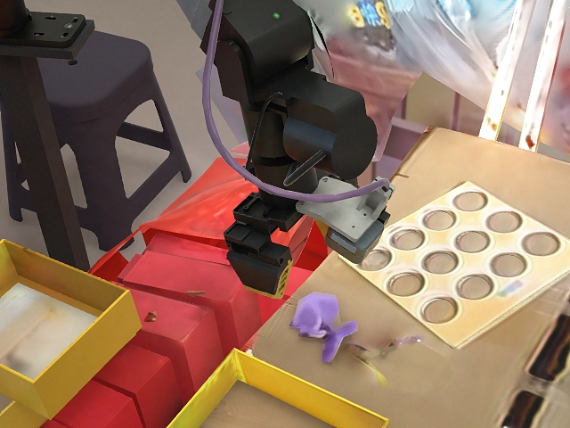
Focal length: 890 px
the purple toy at (310, 312) depth from viewpoint: 0.952 m.
camera depth of the cream insert tray at (507, 288): 0.981 m.
direct distance point (248, 235)–the cream insert tray at (507, 288): 0.324 m.
point (449, 319) distance to camera: 0.955 m.
point (227, 183) depth value: 1.369 m.
measured distance point (419, 302) to the purple toy at (310, 312): 0.123 m.
